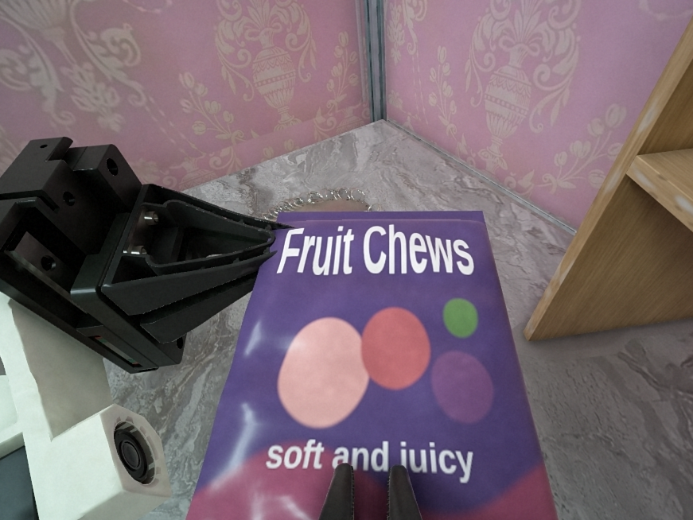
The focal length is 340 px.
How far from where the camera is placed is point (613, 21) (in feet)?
1.106

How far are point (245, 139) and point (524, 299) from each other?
0.576 meters

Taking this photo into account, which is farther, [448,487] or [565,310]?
[565,310]

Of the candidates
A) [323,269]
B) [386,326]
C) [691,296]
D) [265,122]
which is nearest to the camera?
[386,326]

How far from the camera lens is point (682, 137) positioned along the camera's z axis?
0.179 m

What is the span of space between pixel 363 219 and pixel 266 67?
1.903 ft

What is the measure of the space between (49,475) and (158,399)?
27.9 centimetres

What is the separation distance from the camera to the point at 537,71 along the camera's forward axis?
1.400 feet

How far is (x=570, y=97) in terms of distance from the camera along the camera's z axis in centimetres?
40.3

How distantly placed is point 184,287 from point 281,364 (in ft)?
0.184

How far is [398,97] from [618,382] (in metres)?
0.627

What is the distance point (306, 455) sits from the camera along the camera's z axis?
99 millimetres

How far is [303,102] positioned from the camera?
69.7cm

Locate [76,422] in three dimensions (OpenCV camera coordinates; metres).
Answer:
(-0.089, 0.054, 0.116)

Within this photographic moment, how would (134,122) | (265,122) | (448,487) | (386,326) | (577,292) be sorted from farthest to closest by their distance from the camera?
(265,122) > (134,122) > (577,292) > (386,326) > (448,487)

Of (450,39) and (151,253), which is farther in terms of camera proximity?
(450,39)

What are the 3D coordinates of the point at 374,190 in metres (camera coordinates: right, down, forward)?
(0.047, -0.111, 0.549)

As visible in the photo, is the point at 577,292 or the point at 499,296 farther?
the point at 577,292

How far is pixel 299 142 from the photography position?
74.3 cm

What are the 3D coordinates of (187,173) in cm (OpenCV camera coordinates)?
(-29.6, -16.0, 66.5)

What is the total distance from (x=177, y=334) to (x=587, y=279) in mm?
298

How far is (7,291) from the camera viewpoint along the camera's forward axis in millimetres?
123

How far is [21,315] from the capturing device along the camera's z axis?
5.00 inches
